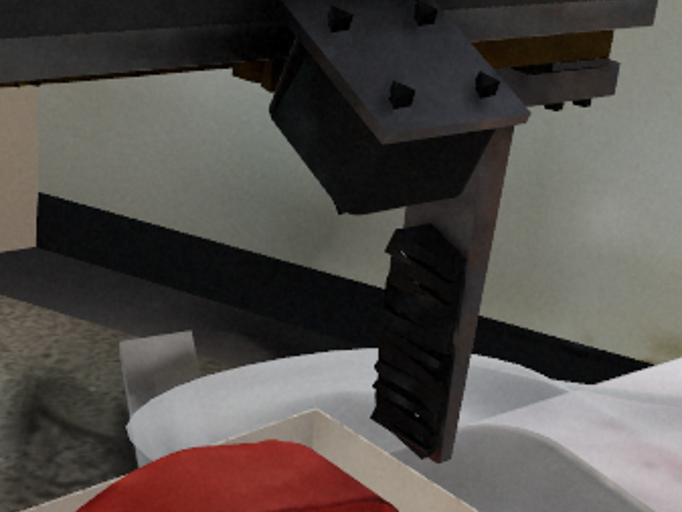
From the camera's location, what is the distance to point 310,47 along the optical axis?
0.187 metres

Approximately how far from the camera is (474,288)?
27.0 cm

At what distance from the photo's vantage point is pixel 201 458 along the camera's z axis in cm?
26.8

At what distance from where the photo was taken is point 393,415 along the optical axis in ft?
0.948

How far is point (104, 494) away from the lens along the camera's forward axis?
259mm

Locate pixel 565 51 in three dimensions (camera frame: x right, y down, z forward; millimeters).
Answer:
(42, -38, 250)

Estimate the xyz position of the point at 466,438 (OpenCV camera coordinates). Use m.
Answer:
(0.039, 0.057, 0.412)

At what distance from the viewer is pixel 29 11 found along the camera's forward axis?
0.582 ft

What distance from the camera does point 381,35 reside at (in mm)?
193

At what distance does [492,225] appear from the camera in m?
0.266

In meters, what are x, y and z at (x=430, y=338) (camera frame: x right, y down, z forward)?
(0.018, 0.017, 0.274)

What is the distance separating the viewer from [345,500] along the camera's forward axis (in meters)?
0.266
